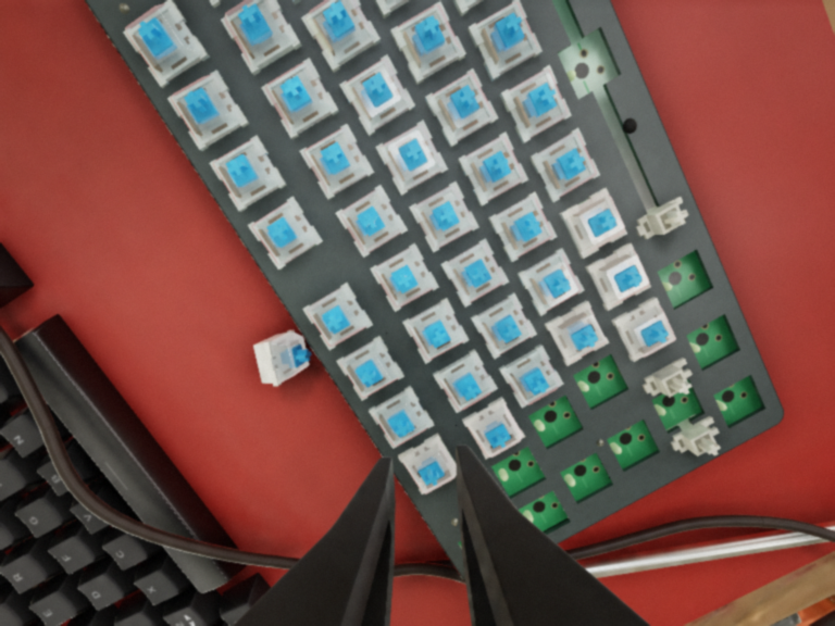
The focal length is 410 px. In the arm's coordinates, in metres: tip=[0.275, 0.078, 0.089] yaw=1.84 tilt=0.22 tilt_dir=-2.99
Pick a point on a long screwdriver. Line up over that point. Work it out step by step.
Long screwdriver: at (645, 562)
Spot straight below the gripper: (422, 431)
Error right in the picture ≈ 0.083 m
Error up in the picture ≈ -0.068 m
Picture right, in the arm's axes = (cos(yaw), sin(yaw)) = (cos(1.84), sin(1.84)) = (-0.266, 0.964)
Picture up, in the arm's axes = (-sin(yaw), cos(yaw)) = (-0.964, -0.266)
Move = error right · picture right + error up · picture up = 0.083 · (-0.266, 0.964) + (-0.068) · (-0.964, -0.266) = (0.043, 0.098) m
Goal = tip + move = (0.275, 0.078) + (0.043, 0.098) = (0.318, 0.176) m
Length of the move = √(0.043² + 0.098²) = 0.107 m
Already lined up (within 0.02 m)? 0.107 ≥ 0.02, so no
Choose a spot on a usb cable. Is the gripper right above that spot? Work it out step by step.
Usb cable: at (195, 547)
Spot straight below the gripper: (422, 431)
Error right in the picture ≈ -0.083 m
Error up in the picture ≈ -0.045 m
Picture right, in the arm's axes = (cos(yaw), sin(yaw)) = (cos(1.84), sin(1.84)) = (-0.266, 0.964)
Picture up, in the arm's axes = (-sin(yaw), cos(yaw)) = (-0.964, -0.266)
Move = error right · picture right + error up · picture up = -0.083 · (-0.266, 0.964) + (-0.045) · (-0.964, -0.266) = (0.065, -0.068) m
Goal = tip + move = (0.275, 0.078) + (0.065, -0.068) = (0.340, 0.010) m
Length of the move = √(0.065² + (-0.068)²) = 0.094 m
Lined up (within 0.02 m)? 0.094 ≥ 0.02, so no
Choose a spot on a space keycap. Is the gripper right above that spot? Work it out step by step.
Space keycap: at (181, 513)
Spot straight below the gripper: (422, 431)
Error right in the picture ≈ -0.091 m
Error up in the picture ≈ -0.035 m
Picture right, in the arm's axes = (cos(yaw), sin(yaw)) = (cos(1.84), sin(1.84)) = (-0.266, 0.964)
Picture up, in the arm's axes = (-sin(yaw), cos(yaw)) = (-0.964, -0.266)
Move = error right · picture right + error up · picture up = -0.091 · (-0.266, 0.964) + (-0.035) · (-0.964, -0.266) = (0.058, -0.078) m
Goal = tip + move = (0.275, 0.078) + (0.058, -0.078) = (0.333, 0.000) m
Length of the move = √(0.058² + (-0.078)²) = 0.097 m
Lined up (within 0.02 m)? 0.097 ≥ 0.02, so no
